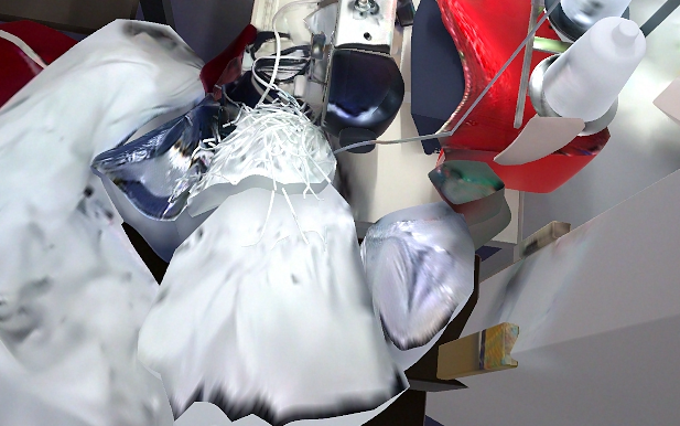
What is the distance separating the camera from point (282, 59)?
132.8 cm

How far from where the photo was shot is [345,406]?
1.063m

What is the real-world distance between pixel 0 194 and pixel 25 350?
285 mm

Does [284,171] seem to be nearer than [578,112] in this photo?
No

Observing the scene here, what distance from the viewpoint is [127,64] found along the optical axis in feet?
4.392

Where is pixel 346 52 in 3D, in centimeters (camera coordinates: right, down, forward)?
(1.1, -25.7, 111.9)

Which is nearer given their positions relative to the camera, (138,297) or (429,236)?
(429,236)

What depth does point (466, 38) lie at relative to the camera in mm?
1225

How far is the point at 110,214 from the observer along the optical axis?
4.145ft

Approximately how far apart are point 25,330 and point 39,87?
19.86 inches

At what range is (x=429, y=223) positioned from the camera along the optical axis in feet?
3.703

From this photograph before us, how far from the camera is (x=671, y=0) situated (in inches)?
36.43

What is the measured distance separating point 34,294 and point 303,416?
494 millimetres

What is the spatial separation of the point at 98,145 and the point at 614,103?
88.5cm

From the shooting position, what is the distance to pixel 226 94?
4.230 feet

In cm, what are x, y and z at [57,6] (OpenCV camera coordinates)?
(-65.9, -48.3, 162.9)

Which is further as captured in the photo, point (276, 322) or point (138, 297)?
point (138, 297)
